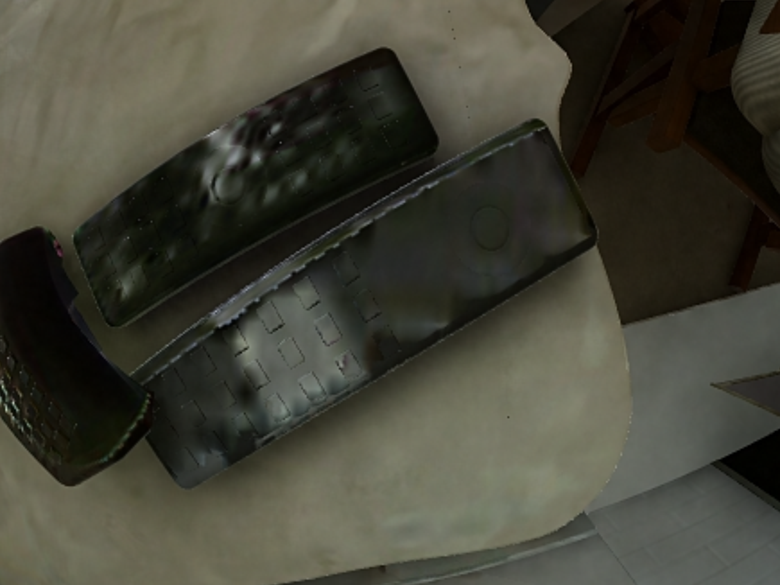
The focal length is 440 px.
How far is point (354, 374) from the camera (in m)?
0.136
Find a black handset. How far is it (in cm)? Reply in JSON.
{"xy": [51, 413], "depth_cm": 10.2}
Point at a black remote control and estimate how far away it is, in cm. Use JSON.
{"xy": [194, 218], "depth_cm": 12.9}
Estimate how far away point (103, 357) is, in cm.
11.6
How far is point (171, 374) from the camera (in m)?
0.130
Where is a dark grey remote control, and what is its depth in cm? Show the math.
Pixel: (260, 363)
Edges: (319, 237), (397, 367)
Size in the image = √((397 − 319)² + (367 − 237)²) = 152 px
Real size ≈ 4.7 cm
Depth = focal length × real size ÷ size in the image = 440 × 4.7 ÷ 152 = 13.6 cm
